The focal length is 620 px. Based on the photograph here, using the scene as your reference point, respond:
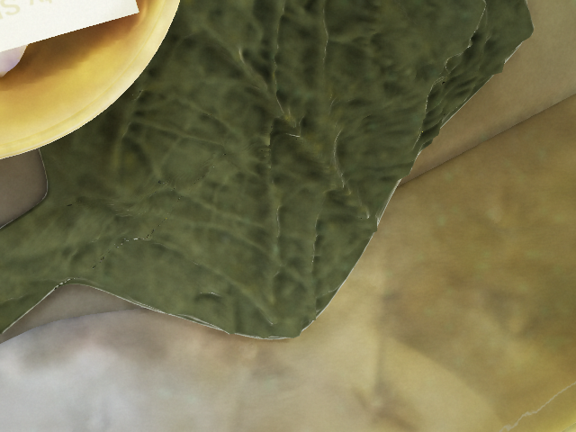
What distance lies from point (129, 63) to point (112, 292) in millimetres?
280

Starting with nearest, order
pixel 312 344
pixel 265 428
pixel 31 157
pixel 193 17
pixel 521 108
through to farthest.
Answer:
pixel 193 17 < pixel 31 157 < pixel 265 428 < pixel 312 344 < pixel 521 108

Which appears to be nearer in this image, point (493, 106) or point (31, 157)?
point (31, 157)

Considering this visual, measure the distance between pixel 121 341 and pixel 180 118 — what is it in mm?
248

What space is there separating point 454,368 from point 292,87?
29.6 cm

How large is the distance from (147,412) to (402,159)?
0.35m

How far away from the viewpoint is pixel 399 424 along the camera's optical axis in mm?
556

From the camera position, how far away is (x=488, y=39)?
0.63m

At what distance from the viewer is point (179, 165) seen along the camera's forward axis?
561mm

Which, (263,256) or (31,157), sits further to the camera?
(263,256)

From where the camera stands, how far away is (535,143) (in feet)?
2.48

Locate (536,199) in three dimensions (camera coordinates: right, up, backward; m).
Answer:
(0.284, 0.019, -0.711)

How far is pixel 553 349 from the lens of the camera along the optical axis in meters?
0.57

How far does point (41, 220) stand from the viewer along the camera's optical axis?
55.9 centimetres

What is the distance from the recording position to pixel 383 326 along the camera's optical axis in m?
0.63

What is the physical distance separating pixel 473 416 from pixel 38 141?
1.385 ft

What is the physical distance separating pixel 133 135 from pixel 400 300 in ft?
1.05

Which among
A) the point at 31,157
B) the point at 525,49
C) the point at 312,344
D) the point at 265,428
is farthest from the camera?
the point at 525,49

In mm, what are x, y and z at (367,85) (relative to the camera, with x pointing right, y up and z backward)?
(76, 125, -596)

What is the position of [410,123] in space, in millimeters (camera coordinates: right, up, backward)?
(120, 90, -607)

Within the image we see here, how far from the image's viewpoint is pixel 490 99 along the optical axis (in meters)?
0.73

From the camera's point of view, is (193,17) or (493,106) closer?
(193,17)

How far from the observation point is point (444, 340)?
59.5cm
